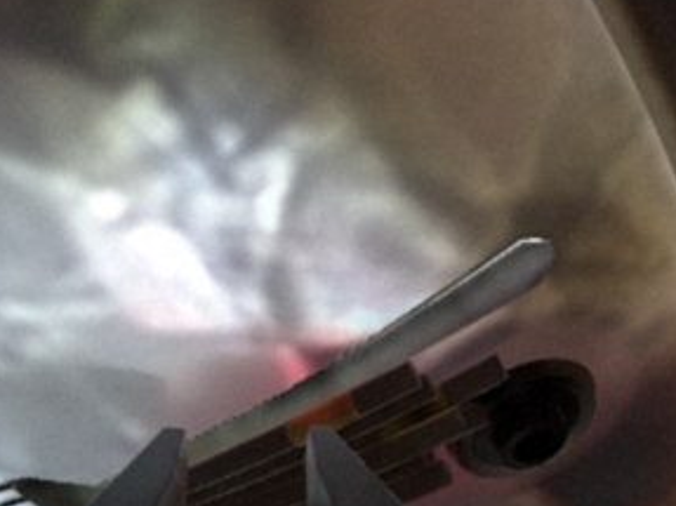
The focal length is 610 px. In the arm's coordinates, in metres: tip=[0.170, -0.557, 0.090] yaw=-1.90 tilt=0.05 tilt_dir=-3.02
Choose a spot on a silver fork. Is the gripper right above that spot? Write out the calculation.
Silver fork: at (312, 391)
Spot straight below the gripper: (245, 368)
Gap right in the image ≈ 0.013 m
Gap up in the image ≈ -0.001 m
Image right, in the arm's axes = (cos(yaw), sin(yaw)) = (cos(-1.90), sin(-1.90)) = (-0.323, -0.946)
Image up, in the arm's axes = (-sin(yaw), cos(yaw)) = (0.946, -0.323)
Move = gap right × image right + gap up × image up = 0.013 × (-0.323, -0.946) + (-0.001) × (0.946, -0.323) = (-0.005, -0.012) m
New position = tip + move = (0.170, -0.557) + (-0.005, -0.012) = (0.165, -0.569) m
Length of the move = √((-0.005)² + (-0.012)²) = 0.013 m
Lined up (within 0.02 m)? 0.013 < 0.02, so yes
